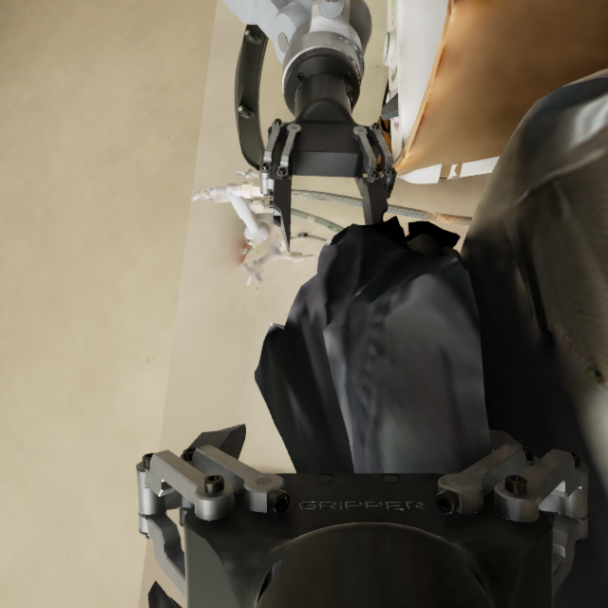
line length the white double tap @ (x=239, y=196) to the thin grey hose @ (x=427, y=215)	0.36 meters
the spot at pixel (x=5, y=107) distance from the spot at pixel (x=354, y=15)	1.59 meters
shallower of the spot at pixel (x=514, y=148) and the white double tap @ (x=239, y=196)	the spot at pixel (x=514, y=148)
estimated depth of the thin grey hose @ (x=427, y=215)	0.76 meters
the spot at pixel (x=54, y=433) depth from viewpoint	1.02 meters
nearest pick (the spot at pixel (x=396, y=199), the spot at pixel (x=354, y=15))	the spot at pixel (x=354, y=15)
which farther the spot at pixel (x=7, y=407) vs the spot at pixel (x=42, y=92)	the spot at pixel (x=42, y=92)
